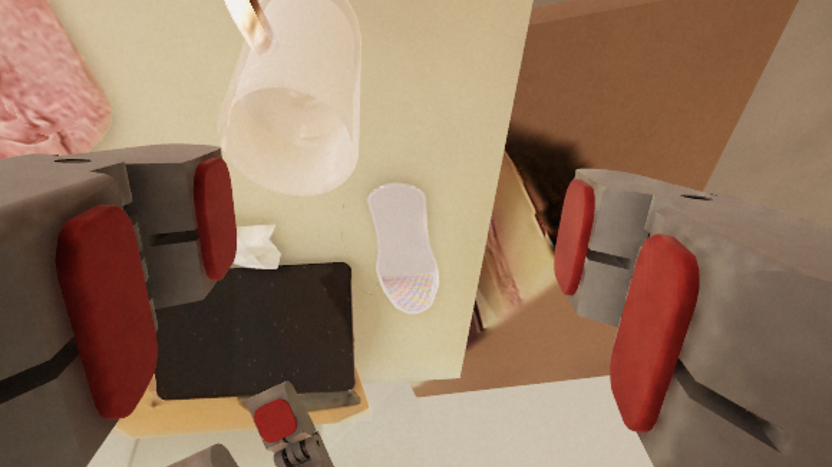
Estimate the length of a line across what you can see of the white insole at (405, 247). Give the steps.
True size ~ 6.4 cm
Edge pixels: (378, 252), (430, 244)
Apparent size = sqrt((430 - 378)**2 + (252 - 244)**2) = 53 px
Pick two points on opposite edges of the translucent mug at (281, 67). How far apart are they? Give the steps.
True size ~ 7.9 cm
Edge pixels: (235, 66), (361, 69)
Apparent size = sqrt((361 - 235)**2 + (69 - 66)**2) = 126 px
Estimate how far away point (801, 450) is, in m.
0.048
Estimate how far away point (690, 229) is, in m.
0.066
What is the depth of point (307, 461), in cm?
36.1
